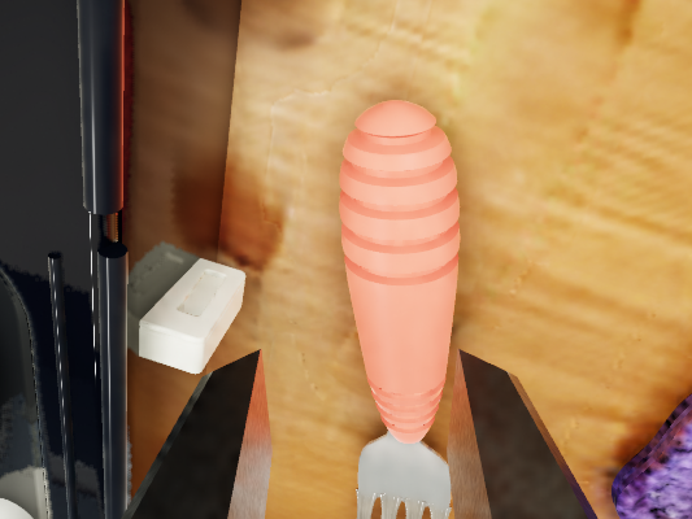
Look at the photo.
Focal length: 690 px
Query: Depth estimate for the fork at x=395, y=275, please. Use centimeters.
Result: 13.7 cm.
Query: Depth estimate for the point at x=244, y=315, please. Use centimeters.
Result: 17.9 cm.
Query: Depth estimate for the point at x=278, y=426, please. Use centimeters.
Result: 20.0 cm.
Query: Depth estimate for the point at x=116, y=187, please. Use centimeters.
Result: 11.0 cm.
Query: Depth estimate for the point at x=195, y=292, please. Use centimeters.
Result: 15.1 cm.
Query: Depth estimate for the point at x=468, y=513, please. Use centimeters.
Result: 10.0 cm.
